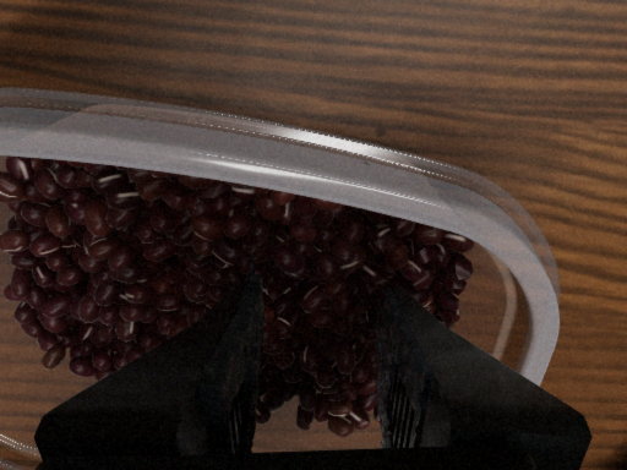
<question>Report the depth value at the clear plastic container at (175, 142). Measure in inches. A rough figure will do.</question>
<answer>5</answer>
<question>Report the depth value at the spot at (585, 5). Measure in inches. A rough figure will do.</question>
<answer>7</answer>
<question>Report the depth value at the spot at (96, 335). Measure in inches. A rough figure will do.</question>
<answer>8</answer>
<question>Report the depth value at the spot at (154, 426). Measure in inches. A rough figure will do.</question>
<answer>3</answer>
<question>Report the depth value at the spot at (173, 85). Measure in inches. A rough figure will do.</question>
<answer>7</answer>
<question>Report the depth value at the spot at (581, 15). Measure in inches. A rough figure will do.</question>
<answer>7</answer>
